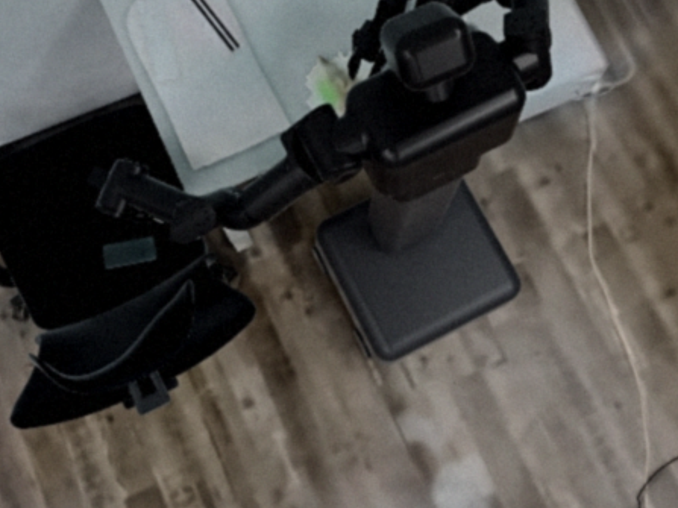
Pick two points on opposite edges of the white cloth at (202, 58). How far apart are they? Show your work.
True size ~ 24.4 cm
Edge pixels: (153, 82), (245, 38)
Size in pixels = sqrt((245 - 153)**2 + (82 - 38)**2) = 102 px
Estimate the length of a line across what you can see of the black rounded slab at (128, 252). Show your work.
True size ~ 13.3 cm
Edge pixels: (103, 257), (155, 247)
Size in pixels = sqrt((155 - 103)**2 + (257 - 247)**2) = 53 px
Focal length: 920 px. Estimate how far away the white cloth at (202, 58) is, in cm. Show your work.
Depth = focal length * true size / size in pixels = 920 * 24.4 / 102 = 220.1 cm
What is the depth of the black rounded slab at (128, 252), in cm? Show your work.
Depth = focal length * true size / size in pixels = 920 * 13.3 / 53 = 230.9 cm
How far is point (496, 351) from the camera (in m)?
2.829
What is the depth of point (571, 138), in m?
3.061
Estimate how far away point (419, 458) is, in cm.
271.6
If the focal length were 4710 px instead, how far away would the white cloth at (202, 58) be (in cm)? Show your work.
Depth = focal length * true size / size in pixels = 4710 * 24.4 / 102 = 1126.7 cm
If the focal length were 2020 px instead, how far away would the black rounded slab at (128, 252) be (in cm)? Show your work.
Depth = focal length * true size / size in pixels = 2020 * 13.3 / 53 = 506.9 cm
